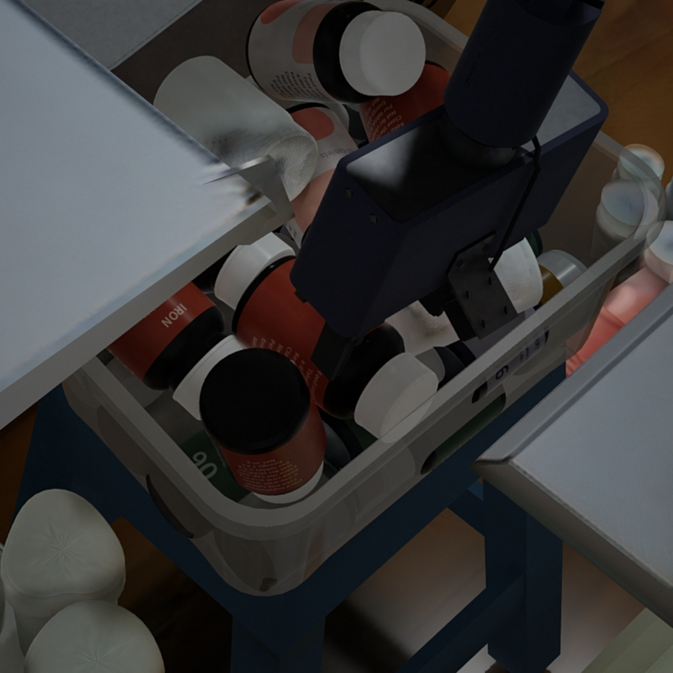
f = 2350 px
distance the surface at 53,664 to the red label bottle at 257,452: 0.28 m
camera-nearest of the red label bottle at 257,452 and the surface at 341,189: the surface at 341,189
foreground pick, the surface at 53,664 vs the plastic bin at 635,206: the surface at 53,664
depth to the surface at 542,661: 1.80 m
the surface at 343,574 camera range: 1.41 m
measured depth of the surface at 309,394: 1.23 m
3D distance between the surface at 309,394 and the plastic bin at 635,206: 0.26 m
range to the surface at 331,589: 1.41 m
